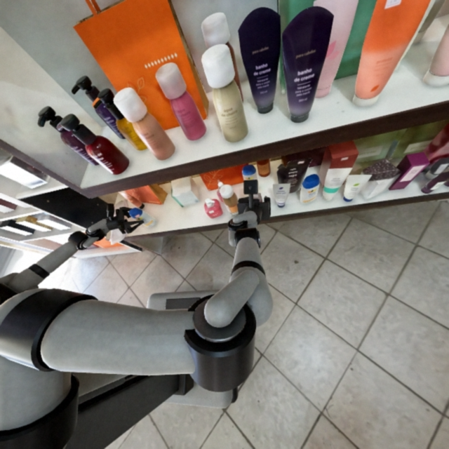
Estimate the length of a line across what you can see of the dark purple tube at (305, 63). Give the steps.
Real size ≈ 7.8 cm
Opposite edges: (282, 59), (322, 67)
Size in the image = √((322 − 282)² + (67 − 59)²) = 41 px
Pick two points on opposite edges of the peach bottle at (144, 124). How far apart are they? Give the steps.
Real size ≈ 5.6 cm
Opposite edges: (135, 131), (154, 117)
Size in the image = √((154 − 135)² + (131 − 117)²) = 24 px
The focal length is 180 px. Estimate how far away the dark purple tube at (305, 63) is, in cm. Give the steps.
Distance = focal length × real size ÷ size in the image = 180 × 7.8 ÷ 41 = 34.2 cm
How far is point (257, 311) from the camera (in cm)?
25.0
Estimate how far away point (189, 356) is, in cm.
19.6
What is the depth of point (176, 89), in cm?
39.9
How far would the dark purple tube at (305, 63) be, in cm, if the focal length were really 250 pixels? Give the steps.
Distance = focal length × real size ÷ size in the image = 250 × 7.8 ÷ 41 = 47.6 cm
